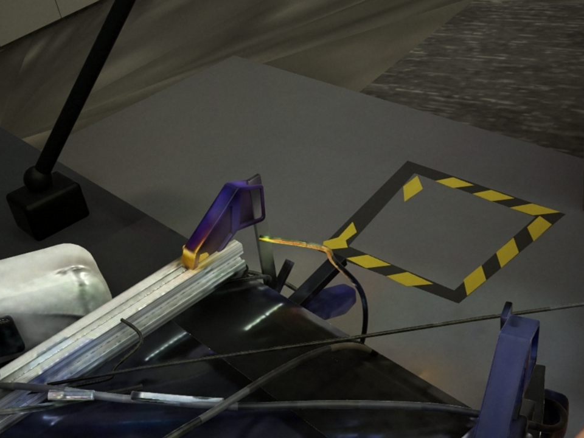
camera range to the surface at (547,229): 204 centimeters
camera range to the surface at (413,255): 206 centimeters
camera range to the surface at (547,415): 53 centimeters
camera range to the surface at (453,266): 199 centimeters
